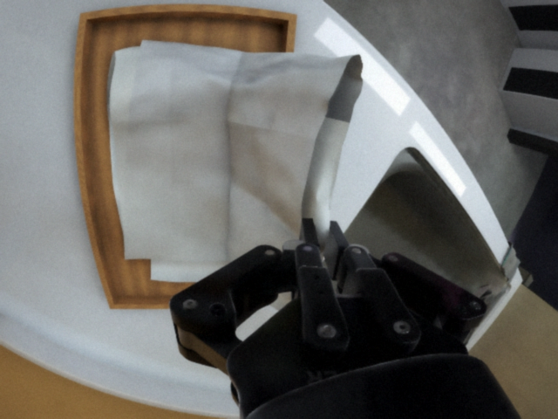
Operator question: how far should I jog the arm left/right and up/down to center on the wooden tray wall at (78, 120)?
1: right 21 cm; down 8 cm 2: right 21 cm; up 8 cm 3: left 21 cm; up 8 cm 4: left 21 cm; down 8 cm
3
How far forward of the tool tip is the wooden tray wall at (78, 120), along the tool axis?
1: 4 cm 2: 6 cm 3: 3 cm 4: 2 cm
2
